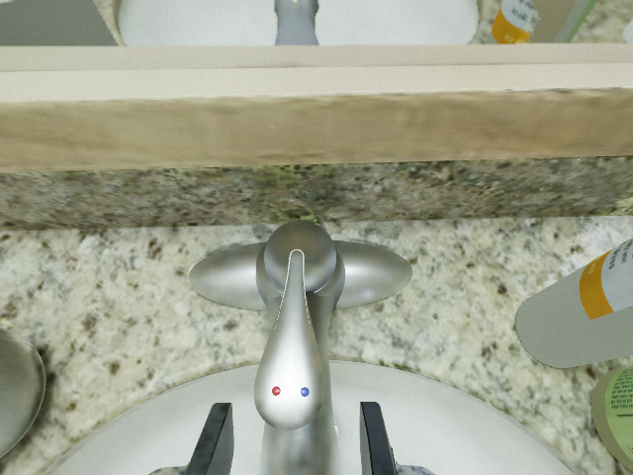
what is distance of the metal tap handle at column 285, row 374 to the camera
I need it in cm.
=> 14.8 cm
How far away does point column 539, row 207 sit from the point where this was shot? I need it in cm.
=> 30.2 cm
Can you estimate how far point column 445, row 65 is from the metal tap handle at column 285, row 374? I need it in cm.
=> 16.5 cm
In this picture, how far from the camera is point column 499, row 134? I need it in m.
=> 0.219 m
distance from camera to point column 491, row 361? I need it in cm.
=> 26.9 cm
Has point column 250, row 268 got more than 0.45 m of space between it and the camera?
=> no
